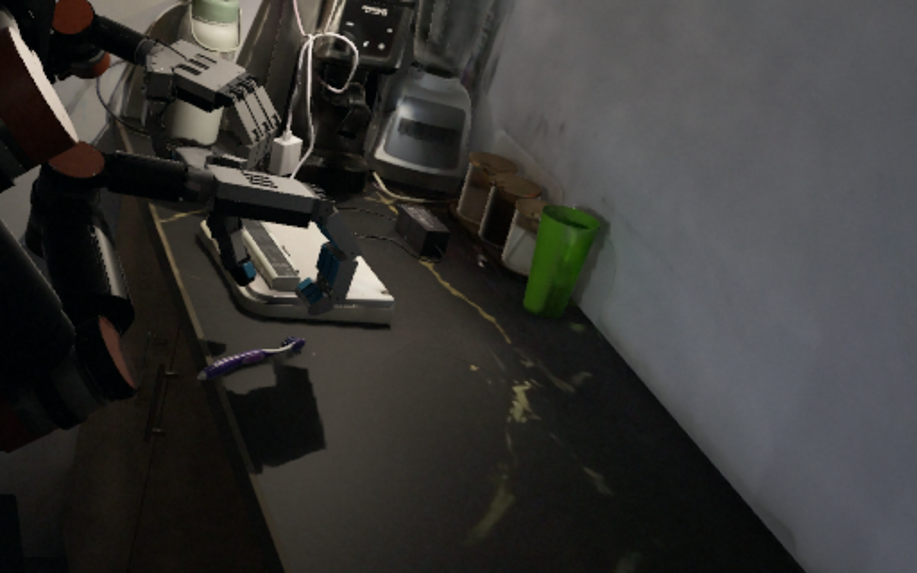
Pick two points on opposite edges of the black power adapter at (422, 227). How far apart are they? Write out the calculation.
Real size ≈ 5.8 cm
Opposite edges: (407, 243), (434, 216)
Size in the image = √((434 − 407)² + (243 − 216)²) = 38 px
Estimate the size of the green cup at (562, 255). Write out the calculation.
Real size ≈ 16.6 cm
Opposite edges: (550, 318), (572, 207)
Size in the image = √((572 − 550)² + (318 − 207)²) = 113 px
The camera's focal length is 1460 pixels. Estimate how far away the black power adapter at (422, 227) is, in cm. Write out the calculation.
Depth = focal length × real size ÷ size in the image = 1460 × 5.8 ÷ 38 = 222.8 cm
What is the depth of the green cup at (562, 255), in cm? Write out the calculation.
Depth = focal length × real size ÷ size in the image = 1460 × 16.6 ÷ 113 = 214.5 cm
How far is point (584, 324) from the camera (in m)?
2.150
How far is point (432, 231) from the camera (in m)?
2.216
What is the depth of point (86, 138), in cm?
246.2
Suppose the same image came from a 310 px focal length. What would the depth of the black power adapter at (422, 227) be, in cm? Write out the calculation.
Depth = focal length × real size ÷ size in the image = 310 × 5.8 ÷ 38 = 47.3 cm
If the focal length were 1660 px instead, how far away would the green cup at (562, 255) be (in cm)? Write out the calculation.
Depth = focal length × real size ÷ size in the image = 1660 × 16.6 ÷ 113 = 243.9 cm
